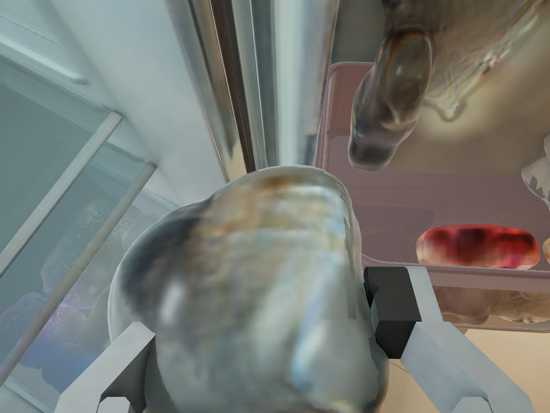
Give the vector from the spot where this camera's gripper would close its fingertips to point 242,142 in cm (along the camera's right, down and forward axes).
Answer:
(-3.5, -8.0, 29.6)

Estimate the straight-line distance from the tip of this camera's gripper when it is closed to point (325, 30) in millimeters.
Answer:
122

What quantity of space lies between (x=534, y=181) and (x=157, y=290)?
1.083 feet

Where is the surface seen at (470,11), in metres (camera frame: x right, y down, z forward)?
(0.101, -0.100, 0.221)

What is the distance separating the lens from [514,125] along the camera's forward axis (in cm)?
28.2

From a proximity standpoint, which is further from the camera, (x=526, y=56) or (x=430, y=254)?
(x=430, y=254)

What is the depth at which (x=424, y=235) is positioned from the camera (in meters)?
0.327

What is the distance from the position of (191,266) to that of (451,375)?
0.060 metres

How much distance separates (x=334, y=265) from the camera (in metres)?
0.098

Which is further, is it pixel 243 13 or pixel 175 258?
pixel 243 13

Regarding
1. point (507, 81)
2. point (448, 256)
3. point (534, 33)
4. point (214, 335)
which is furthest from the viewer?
point (448, 256)

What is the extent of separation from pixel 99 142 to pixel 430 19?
420mm

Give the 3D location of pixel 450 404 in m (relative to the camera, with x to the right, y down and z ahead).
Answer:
(0.039, 0.043, 0.094)

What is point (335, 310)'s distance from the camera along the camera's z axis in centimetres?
9.5

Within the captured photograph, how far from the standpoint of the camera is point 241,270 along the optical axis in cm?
9.5

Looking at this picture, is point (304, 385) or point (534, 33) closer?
point (304, 385)

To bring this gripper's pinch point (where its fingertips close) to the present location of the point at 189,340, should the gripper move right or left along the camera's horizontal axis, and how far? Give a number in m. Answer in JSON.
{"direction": "left", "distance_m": 0.022}

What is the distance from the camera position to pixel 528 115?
272 millimetres

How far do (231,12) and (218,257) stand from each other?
0.193 m

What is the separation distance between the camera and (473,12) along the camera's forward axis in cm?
22.1

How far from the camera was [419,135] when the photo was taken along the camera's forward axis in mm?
306

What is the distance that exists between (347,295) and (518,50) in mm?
202

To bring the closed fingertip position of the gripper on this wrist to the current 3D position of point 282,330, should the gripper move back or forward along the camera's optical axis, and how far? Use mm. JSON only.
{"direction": "back", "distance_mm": 24}

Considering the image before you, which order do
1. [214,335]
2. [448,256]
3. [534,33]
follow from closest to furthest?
[214,335]
[534,33]
[448,256]

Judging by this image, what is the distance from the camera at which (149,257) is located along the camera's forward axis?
0.334 ft

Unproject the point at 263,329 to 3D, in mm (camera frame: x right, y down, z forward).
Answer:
(-2, 26, 91)

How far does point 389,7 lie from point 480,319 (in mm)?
483
